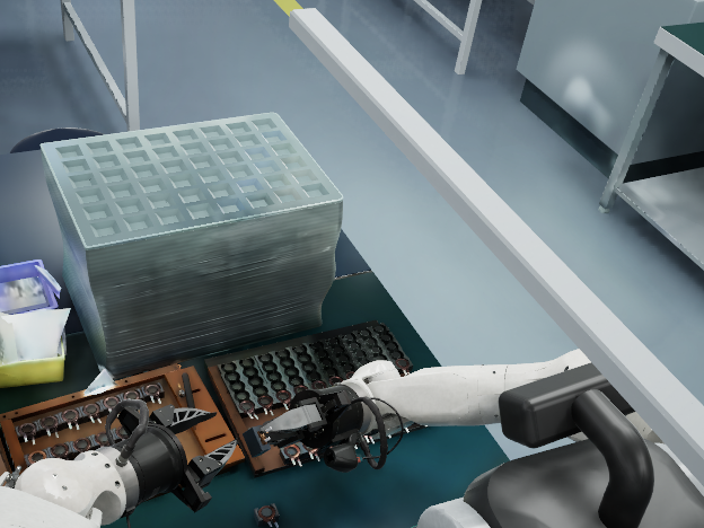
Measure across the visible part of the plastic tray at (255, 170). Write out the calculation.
Real size ≈ 42.3 cm
Edge pixels: (62, 197), (309, 152)
Size in pixels = √((309 - 62)² + (197 - 152)²) = 251 px
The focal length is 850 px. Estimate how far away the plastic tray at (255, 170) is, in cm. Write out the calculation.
Depth = focal length · real size / size in pixels = 850 · 42.3 / 251 = 143.2 cm
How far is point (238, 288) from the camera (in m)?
1.42
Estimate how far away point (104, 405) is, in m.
1.34
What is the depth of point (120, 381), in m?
1.39
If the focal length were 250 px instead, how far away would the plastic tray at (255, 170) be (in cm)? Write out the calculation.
Depth = focal length · real size / size in pixels = 250 · 42.3 / 251 = 42.1 cm
